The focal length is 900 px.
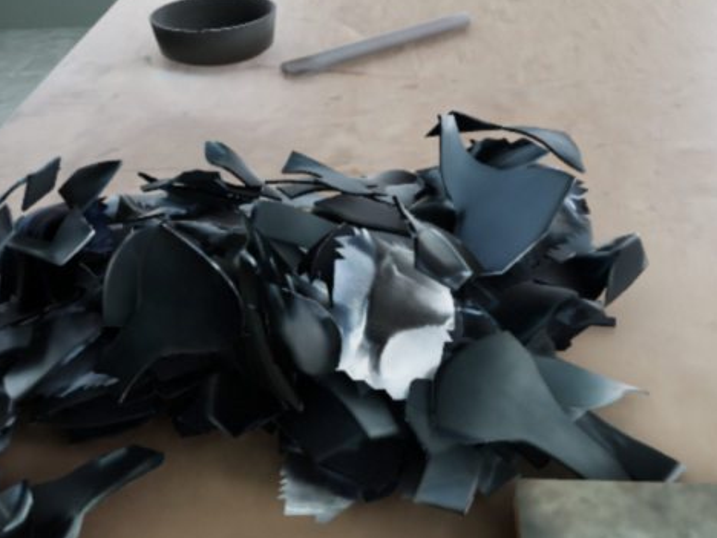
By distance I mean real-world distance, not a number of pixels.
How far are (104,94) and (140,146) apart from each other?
4.51 inches

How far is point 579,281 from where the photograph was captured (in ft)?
1.370

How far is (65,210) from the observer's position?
1.258ft

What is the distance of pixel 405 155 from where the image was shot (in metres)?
0.597

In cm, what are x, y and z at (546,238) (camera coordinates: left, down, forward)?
(-8.1, -1.3, 39.0)

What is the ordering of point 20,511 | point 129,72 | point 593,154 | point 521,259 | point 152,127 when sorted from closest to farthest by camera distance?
1. point 20,511
2. point 521,259
3. point 593,154
4. point 152,127
5. point 129,72

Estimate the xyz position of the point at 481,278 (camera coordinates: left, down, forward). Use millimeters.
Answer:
(-54, 4, 393)

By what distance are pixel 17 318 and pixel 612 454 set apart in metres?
0.245

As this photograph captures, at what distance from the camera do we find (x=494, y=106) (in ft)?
2.164

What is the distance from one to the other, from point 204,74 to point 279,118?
122 mm

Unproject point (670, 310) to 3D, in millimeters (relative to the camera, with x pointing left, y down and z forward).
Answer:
(-151, 20, 439)

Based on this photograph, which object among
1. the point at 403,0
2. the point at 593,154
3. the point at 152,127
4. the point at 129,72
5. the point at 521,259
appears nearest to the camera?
the point at 521,259

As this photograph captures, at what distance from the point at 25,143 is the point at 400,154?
27.2cm

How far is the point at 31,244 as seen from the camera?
13.77 inches

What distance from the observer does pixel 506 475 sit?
1.103ft

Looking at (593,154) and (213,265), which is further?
(593,154)

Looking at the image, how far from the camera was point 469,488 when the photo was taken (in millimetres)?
326

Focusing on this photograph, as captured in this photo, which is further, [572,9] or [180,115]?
[572,9]

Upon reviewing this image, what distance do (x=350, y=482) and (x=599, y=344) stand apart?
14.4cm

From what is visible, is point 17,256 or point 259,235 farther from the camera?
point 17,256

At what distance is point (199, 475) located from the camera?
36.0cm

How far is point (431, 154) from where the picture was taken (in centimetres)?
59.8

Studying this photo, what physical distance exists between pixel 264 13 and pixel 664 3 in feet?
1.225
